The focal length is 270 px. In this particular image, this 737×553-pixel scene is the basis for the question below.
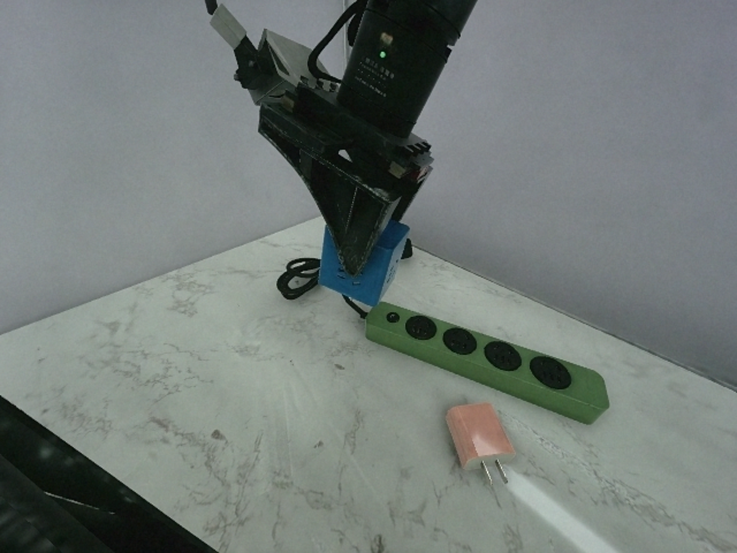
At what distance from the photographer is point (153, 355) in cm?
32.1

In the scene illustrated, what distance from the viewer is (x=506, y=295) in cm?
41.2

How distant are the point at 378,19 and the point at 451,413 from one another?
0.289 meters

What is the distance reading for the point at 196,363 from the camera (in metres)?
0.312

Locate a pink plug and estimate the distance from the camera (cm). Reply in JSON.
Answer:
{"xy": [479, 430], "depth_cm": 23.0}

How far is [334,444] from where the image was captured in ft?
0.805

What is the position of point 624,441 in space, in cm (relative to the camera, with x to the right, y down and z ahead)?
(23.6, 15.2, 24.9)

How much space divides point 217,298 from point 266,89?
303 mm

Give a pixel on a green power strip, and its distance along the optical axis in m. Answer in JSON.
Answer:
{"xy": [586, 385], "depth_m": 0.262}

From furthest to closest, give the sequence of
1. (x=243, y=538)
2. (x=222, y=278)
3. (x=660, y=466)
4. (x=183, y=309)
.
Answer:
(x=222, y=278) → (x=183, y=309) → (x=660, y=466) → (x=243, y=538)

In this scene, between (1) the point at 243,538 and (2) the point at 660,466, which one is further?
(2) the point at 660,466

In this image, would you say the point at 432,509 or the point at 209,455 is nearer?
the point at 432,509

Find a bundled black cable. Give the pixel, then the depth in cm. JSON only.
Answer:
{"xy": [283, 280], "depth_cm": 39.6}

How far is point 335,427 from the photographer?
25.7cm

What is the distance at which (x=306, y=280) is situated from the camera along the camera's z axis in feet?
1.439

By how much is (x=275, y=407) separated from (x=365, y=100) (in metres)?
0.278

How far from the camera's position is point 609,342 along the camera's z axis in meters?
0.341

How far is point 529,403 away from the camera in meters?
0.277

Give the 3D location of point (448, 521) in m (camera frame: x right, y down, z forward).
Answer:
(0.060, 0.185, 0.204)

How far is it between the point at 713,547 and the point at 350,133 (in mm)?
384

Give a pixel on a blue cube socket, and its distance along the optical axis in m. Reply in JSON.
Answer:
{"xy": [329, 272], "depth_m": 0.234}
